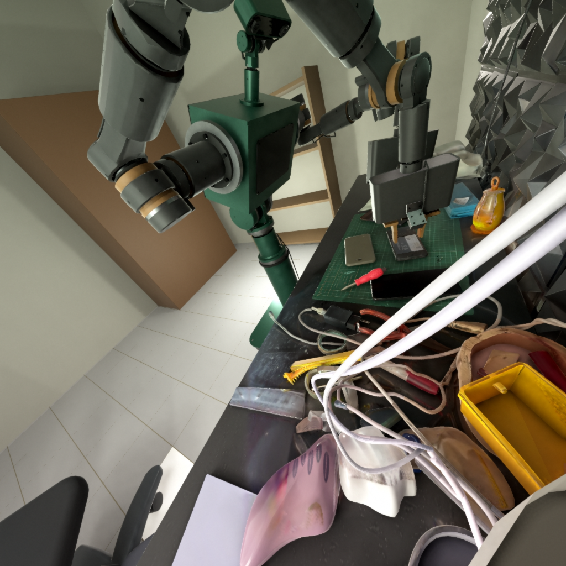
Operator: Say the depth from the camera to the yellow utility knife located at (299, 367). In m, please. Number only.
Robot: 0.371
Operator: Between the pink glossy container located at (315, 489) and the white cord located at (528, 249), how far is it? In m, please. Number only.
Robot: 0.287
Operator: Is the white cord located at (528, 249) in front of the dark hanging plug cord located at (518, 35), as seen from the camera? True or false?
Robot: True
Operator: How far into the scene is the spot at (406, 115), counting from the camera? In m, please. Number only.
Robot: 0.331
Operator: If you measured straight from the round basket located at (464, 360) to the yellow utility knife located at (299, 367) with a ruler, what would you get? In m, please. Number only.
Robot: 0.232
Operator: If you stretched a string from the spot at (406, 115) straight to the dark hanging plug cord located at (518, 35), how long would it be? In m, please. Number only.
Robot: 0.332
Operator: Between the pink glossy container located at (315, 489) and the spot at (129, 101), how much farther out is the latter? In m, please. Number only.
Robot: 0.039
